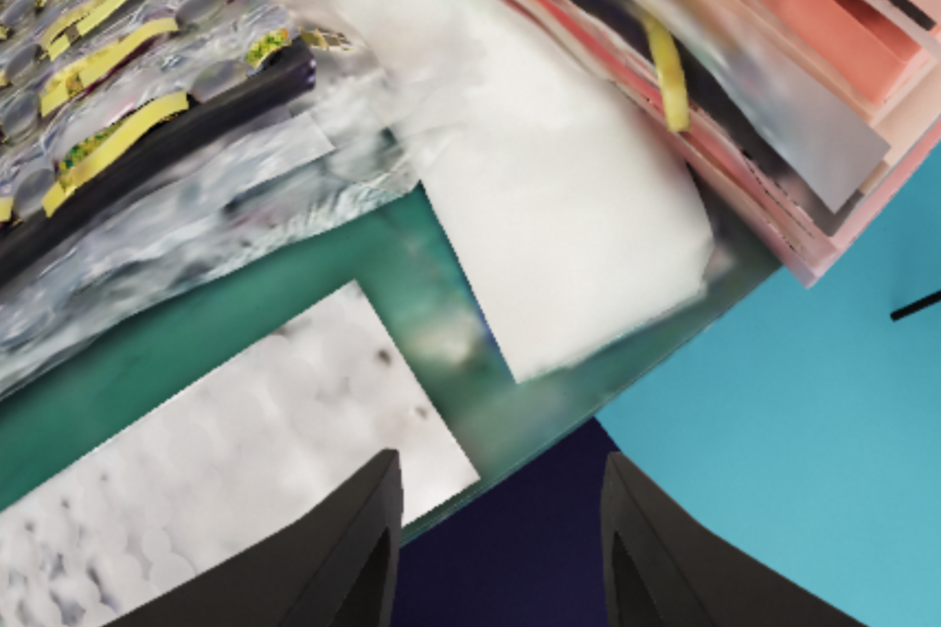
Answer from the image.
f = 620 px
the clear plastic packaging at pixel (123, 90) offset from the gripper tips along pointing direction: 11.1 in
the clear plastic bag at pixel (44, 316) depth (from camera): 13.2 in
the clear plastic packaging at pixel (123, 90) vertical displacement from gripper boresight, wrist camera: Up: 2.0 in
the clear plastic bag at pixel (44, 316) left-right offset from the jaws: Left: 12.0 in
L/R offset from the fingertips to point (207, 301): Left: 8.9 in
point (641, 158) side relative to gripper (left/right): Right
